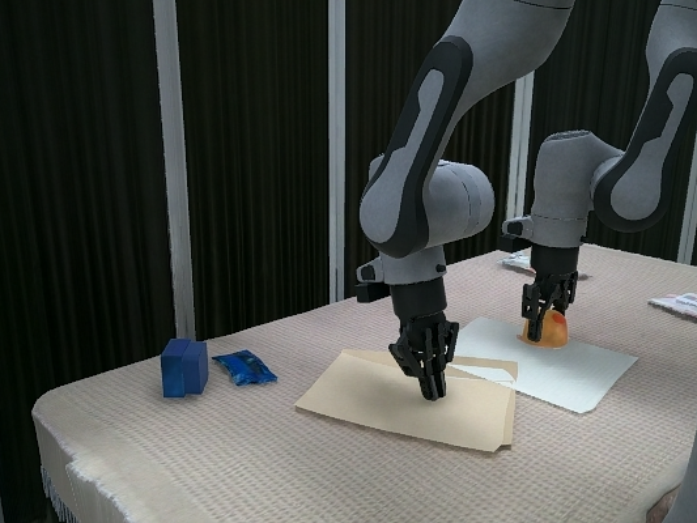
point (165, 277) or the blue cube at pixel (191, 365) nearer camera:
the blue cube at pixel (191, 365)
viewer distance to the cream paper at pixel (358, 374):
40.1 inches
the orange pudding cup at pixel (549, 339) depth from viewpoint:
44.1 inches
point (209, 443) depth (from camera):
32.9 inches
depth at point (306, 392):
37.7 inches
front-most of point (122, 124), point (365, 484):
point (365, 484)
